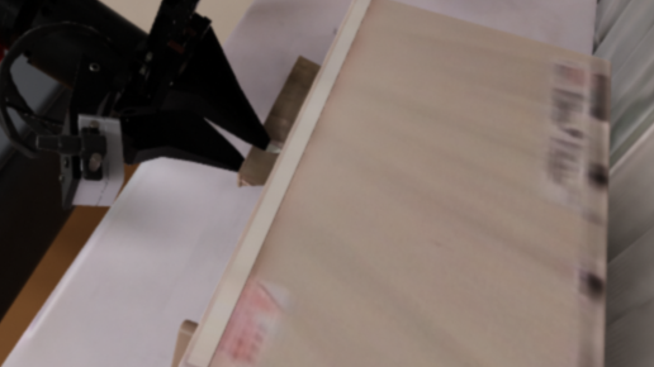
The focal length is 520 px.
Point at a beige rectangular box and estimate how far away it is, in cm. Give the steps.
Location: (417, 285)
Opposite edges: (247, 222), (605, 324)
Span in pixels = √((605 − 247)² + (324 − 222)²) = 372 px
True span ≈ 21.0 cm
Depth = focal length × true span ÷ span in pixels = 520 × 21.0 ÷ 372 = 29.4 cm
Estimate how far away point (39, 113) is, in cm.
67.3
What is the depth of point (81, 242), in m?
1.364
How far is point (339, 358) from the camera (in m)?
0.269
